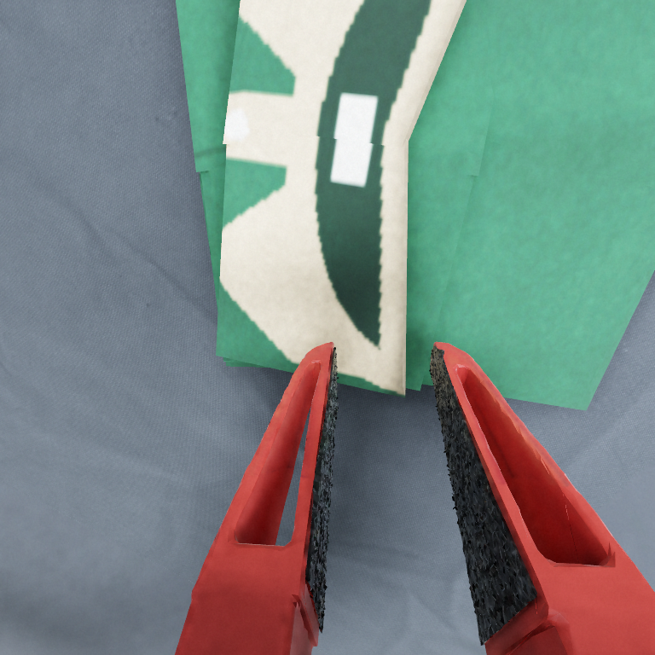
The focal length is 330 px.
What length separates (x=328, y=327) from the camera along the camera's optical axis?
0.123m

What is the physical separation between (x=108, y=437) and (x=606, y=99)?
286 millimetres

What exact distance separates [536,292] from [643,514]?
138 millimetres

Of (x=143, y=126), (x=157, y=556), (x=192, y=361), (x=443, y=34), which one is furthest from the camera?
(x=157, y=556)

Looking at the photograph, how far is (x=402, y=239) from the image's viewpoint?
0.359 ft

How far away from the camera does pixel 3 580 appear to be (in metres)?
0.279

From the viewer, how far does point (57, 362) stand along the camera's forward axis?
0.197 m

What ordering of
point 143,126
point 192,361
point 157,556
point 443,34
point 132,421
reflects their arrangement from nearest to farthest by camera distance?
point 443,34
point 143,126
point 192,361
point 132,421
point 157,556

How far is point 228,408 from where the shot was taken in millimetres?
185

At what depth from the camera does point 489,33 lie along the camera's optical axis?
0.099 metres

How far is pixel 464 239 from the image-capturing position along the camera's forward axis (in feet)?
0.373

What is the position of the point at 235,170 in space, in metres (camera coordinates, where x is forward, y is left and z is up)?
(0.112, 0.031, 0.053)

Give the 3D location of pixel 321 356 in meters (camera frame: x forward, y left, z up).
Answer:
(0.091, 0.002, -0.008)

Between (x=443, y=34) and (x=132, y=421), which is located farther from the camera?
(x=132, y=421)

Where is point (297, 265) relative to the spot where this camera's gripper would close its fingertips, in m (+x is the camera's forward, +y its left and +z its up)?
(0.016, 0.028, 0.032)

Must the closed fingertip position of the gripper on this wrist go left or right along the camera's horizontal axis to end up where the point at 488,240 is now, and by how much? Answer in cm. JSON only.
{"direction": "right", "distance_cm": 3.9}

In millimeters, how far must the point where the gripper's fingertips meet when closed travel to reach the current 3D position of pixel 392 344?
21

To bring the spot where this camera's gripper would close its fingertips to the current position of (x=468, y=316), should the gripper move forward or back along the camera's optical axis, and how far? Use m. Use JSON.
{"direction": "forward", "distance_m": 0.021}

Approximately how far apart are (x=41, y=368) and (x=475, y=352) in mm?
243

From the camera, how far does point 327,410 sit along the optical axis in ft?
0.230

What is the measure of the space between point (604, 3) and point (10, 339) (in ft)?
1.010

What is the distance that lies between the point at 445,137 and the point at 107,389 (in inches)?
8.47

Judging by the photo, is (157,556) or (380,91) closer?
(380,91)

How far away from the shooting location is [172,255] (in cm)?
16.3

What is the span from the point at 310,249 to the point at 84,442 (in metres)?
0.207

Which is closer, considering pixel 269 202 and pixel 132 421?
pixel 269 202

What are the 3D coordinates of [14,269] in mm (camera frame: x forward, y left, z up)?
(182, 173, 32)
